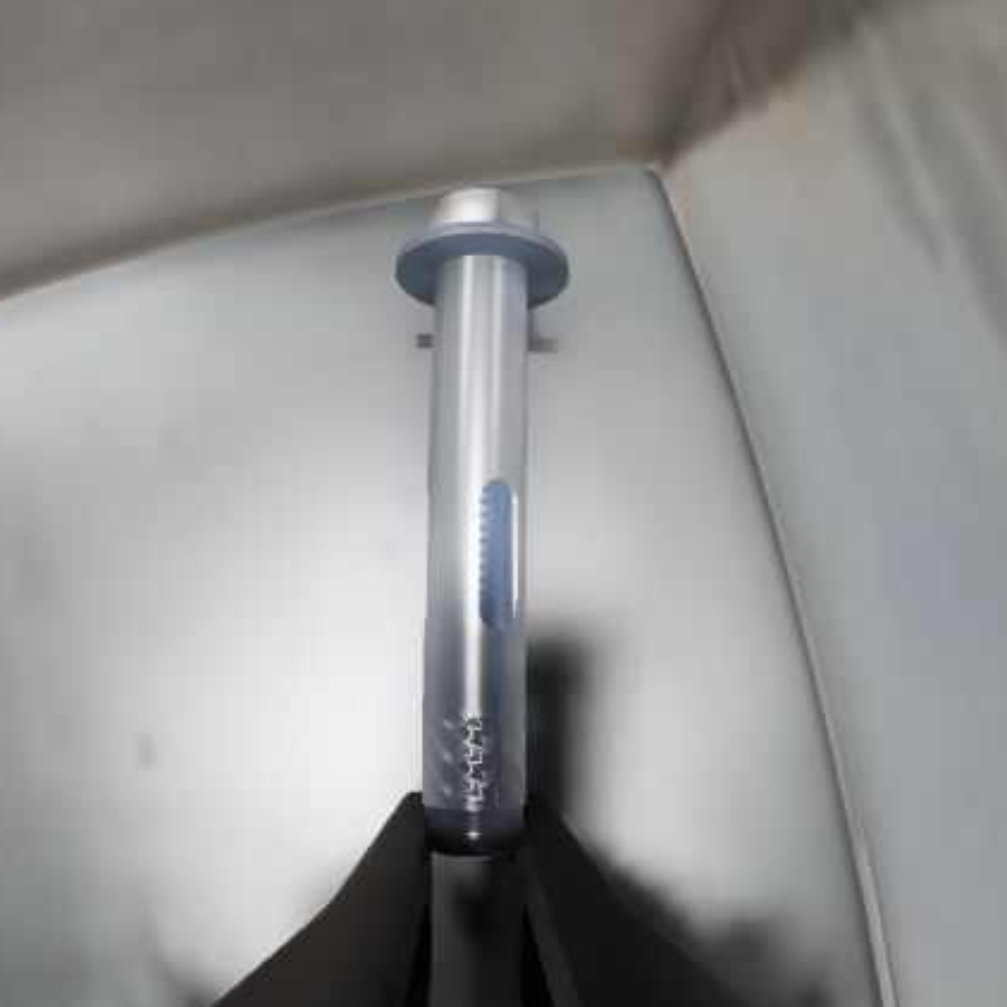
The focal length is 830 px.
Input: What's the camera depth reading for the bolt at 442,831 in centimeters? A rough figure will do.
Output: Somewhere near 9cm.
Input: Estimate the true distance between the silver sleeve at 485,330 and the bolt at 442,831. Report lengths in centimeters. A rough figure will do.
Output: It comes to 6cm.
Input: Can you tell how far the silver metal hardware at 540,258 is from the camera in centimeters? A rough figure will do.
Output: The camera is 10cm from the silver metal hardware at 540,258.
